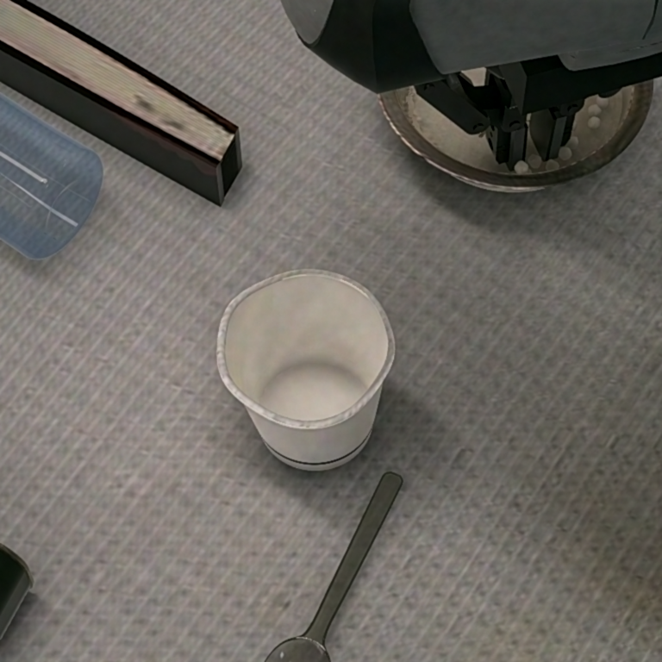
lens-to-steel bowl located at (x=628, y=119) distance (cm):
85.2
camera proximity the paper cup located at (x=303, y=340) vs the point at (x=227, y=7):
paper cup located at (x=303, y=340)
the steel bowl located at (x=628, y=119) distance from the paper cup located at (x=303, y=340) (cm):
19.3
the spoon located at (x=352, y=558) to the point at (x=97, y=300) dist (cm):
18.1
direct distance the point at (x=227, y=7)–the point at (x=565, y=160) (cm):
20.4
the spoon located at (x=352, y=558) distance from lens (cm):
77.9
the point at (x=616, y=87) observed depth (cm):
69.3
